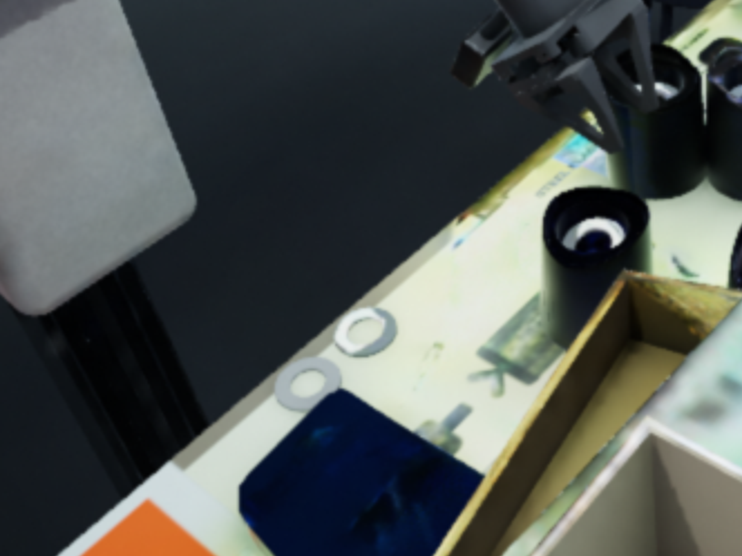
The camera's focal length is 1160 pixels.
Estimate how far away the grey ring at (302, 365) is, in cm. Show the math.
Actual size ≈ 5.8 cm
Edge pixels: (279, 402), (334, 361)
Size in the image = sqrt((334 - 279)^2 + (402 - 361)^2) = 69 px
Depth = focal length * actual size / size in the image = 1160 * 5.8 / 69 = 97.5 cm
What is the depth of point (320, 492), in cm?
88.0
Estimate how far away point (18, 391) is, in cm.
204.6
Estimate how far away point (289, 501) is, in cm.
87.7
